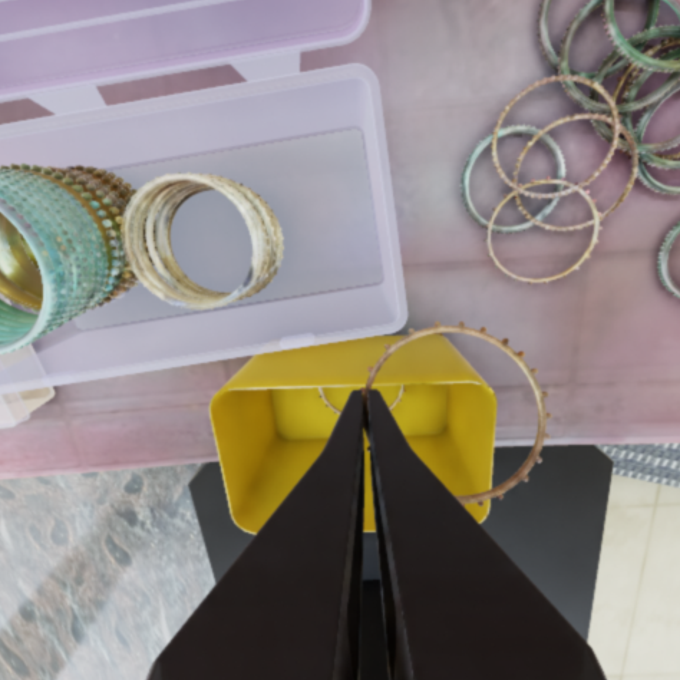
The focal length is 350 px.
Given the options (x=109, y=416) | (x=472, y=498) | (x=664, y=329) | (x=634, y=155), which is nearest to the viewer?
(x=472, y=498)

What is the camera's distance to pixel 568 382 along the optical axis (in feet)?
0.719

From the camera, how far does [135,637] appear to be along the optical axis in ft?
3.585

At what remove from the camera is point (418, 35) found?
0.504ft

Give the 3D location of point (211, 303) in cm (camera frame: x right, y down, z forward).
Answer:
(-6.3, -2.1, 17.8)

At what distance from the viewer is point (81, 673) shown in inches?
46.09

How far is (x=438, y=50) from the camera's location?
0.155 meters

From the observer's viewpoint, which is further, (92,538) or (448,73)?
(92,538)

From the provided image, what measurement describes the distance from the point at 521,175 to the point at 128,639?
1.450m

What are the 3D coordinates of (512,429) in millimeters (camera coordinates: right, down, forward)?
(120, 58, 237)

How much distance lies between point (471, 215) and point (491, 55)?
78 mm

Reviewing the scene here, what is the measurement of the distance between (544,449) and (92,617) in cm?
125.4

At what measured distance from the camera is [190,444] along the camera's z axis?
259mm

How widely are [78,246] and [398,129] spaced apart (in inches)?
6.21

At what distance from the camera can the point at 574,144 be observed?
16.5 centimetres

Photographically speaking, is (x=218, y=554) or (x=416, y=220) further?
(x=218, y=554)

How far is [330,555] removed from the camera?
2.04 inches
